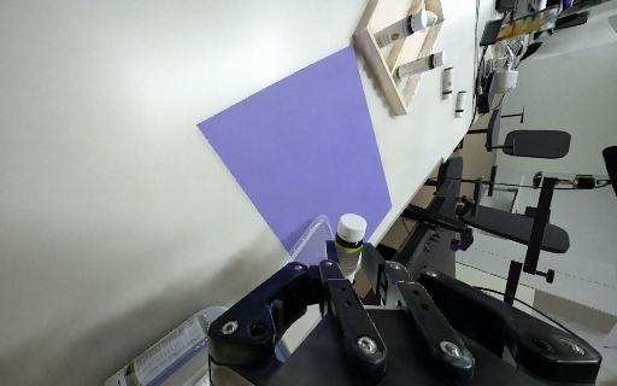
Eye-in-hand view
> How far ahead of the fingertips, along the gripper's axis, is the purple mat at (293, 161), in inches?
Estimated 4.1 in.
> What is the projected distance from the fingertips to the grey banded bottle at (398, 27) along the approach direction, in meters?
About 0.162 m.
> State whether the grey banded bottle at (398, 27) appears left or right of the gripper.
That's right.
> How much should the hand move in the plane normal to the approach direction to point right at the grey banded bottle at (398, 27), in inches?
The alignment correction needed for the grey banded bottle at (398, 27) in the gripper frame is 3.7 in to the right and 10.6 in up.
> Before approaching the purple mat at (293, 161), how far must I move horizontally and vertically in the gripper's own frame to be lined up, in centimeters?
Shift 5.4 cm to the left and 7.7 cm up.
